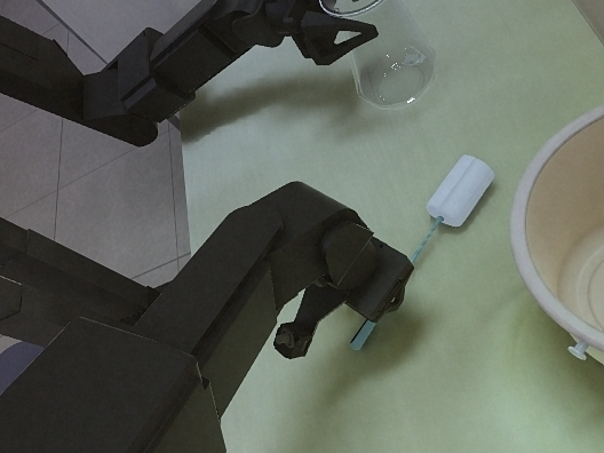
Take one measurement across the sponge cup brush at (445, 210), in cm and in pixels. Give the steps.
Actual size ≈ 4.4 cm
Opposite edges: (430, 200), (462, 223)
Size in pixels = √((462 − 430)² + (223 − 200)²) = 39 px
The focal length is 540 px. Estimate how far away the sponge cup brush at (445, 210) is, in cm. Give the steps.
Distance = focal length × actual size ÷ size in pixels = 540 × 4.4 ÷ 39 = 60.9 cm
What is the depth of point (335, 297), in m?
0.494
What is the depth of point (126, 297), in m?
0.956
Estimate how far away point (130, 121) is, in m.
0.837
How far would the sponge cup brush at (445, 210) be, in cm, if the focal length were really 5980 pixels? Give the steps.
Distance = focal length × actual size ÷ size in pixels = 5980 × 4.4 ÷ 39 = 674.7 cm
